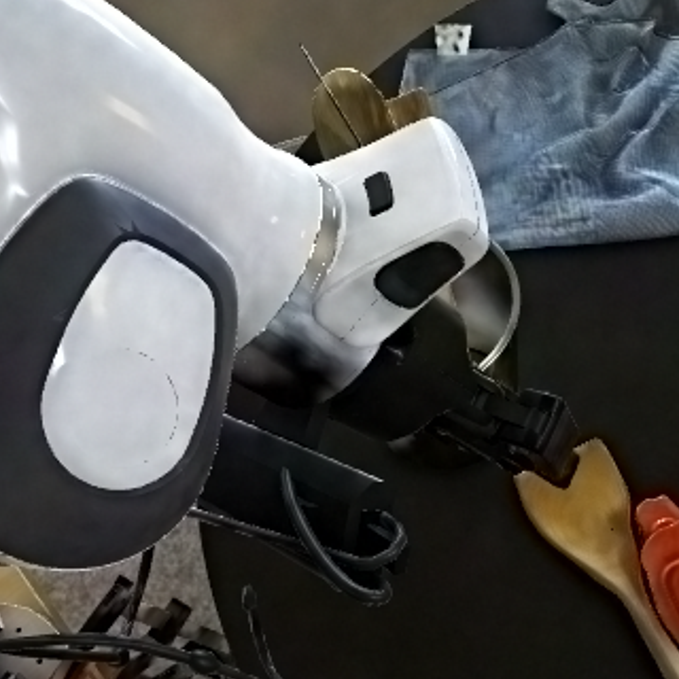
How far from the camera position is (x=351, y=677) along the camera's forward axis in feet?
1.992

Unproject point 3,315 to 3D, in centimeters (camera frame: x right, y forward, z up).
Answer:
(-8.6, 22.4, 0.4)

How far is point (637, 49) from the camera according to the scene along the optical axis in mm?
818

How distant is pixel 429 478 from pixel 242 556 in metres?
0.175

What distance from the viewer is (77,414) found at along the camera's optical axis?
0.225 metres

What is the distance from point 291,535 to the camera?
1.001 feet

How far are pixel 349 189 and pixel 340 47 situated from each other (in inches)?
43.34

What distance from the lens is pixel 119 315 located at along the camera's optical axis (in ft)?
0.773

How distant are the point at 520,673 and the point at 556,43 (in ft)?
2.032

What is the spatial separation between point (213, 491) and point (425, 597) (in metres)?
0.324

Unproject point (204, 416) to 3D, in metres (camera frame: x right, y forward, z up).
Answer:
(-0.040, 0.248, -0.025)

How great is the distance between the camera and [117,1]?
126.4 cm

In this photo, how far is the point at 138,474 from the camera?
235mm

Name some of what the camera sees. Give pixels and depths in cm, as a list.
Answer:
- blue grey cloth (586, 145): 78.8 cm
- wooden utensil (595, 508): 62.2 cm

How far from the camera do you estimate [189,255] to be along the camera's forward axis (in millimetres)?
255
